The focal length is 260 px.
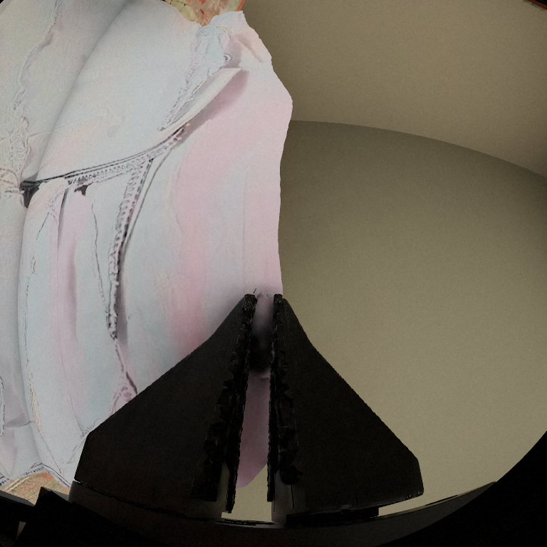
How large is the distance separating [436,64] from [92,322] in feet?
6.40

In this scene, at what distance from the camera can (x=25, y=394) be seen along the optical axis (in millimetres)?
127

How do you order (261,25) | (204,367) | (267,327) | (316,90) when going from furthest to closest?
1. (316,90)
2. (261,25)
3. (267,327)
4. (204,367)

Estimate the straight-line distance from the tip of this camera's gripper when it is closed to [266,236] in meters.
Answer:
0.03

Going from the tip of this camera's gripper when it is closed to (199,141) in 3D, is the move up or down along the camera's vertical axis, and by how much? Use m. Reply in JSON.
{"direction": "up", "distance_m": 0.078}

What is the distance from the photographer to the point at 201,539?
20 mm

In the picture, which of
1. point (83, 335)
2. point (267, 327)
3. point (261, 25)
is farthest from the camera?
point (261, 25)

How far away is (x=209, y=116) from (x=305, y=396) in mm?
131

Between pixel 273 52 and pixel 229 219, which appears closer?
pixel 229 219

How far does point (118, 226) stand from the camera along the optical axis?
0.11 metres

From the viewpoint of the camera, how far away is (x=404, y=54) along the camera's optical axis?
108.4 centimetres

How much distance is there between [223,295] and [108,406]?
100 millimetres

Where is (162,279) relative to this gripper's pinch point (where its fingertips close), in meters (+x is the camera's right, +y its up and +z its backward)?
(-0.045, 0.011, -0.006)

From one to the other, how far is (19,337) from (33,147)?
0.451ft

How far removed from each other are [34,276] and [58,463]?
0.16m

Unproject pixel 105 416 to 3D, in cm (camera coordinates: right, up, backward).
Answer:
(-9.9, -8.4, -11.8)

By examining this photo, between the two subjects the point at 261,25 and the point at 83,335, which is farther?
the point at 261,25

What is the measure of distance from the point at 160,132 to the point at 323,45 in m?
1.80

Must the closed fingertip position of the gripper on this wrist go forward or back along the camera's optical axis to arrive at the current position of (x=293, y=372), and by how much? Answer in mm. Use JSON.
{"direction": "back", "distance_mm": 49}

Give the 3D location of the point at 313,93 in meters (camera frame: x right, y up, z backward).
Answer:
(0.283, 1.289, -1.583)

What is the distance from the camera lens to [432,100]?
1.29 metres

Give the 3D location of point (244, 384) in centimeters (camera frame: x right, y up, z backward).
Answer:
(-0.9, -3.7, -8.2)

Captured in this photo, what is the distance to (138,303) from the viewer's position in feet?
0.37

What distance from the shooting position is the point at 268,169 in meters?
0.11

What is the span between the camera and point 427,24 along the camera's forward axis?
84.1 centimetres

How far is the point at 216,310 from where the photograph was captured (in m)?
0.11

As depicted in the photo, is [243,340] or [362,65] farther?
[362,65]
